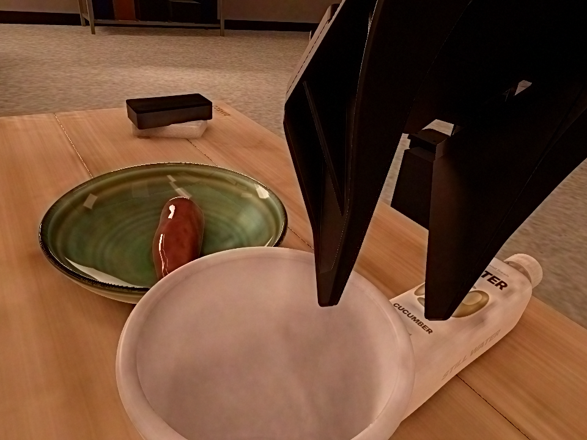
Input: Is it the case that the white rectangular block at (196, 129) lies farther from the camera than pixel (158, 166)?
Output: Yes
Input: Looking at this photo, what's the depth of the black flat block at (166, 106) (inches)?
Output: Roughly 24 inches
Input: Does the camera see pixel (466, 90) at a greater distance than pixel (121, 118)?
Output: No
